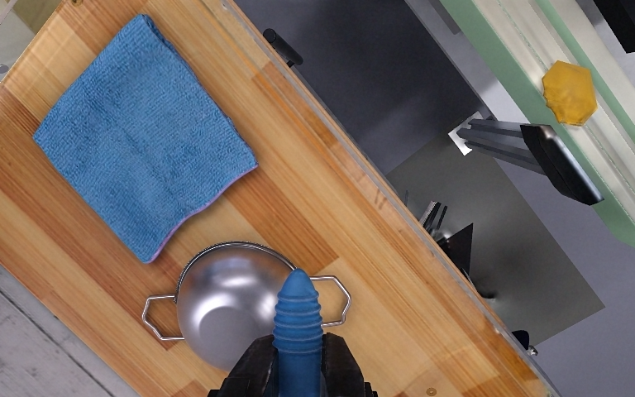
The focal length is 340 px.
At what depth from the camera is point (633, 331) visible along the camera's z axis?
2.436 feet

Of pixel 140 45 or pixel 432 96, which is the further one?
pixel 432 96

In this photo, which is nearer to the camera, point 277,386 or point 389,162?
point 277,386

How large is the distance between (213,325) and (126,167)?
4.32 inches

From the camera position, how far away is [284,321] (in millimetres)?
144

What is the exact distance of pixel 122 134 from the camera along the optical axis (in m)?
0.202

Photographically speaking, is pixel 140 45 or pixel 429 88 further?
pixel 429 88

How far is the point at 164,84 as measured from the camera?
0.627 feet

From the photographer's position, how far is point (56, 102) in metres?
0.199

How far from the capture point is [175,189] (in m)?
0.206

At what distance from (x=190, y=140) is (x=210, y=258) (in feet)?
0.243

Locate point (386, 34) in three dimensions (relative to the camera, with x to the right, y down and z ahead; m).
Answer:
(0.131, -0.312, 0.640)

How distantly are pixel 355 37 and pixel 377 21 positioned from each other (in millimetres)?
48

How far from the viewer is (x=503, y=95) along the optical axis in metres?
0.490

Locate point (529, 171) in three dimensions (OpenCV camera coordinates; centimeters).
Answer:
(42.7, -5.4, 67.8)

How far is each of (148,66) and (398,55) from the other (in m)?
0.560

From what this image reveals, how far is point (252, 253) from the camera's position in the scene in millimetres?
212
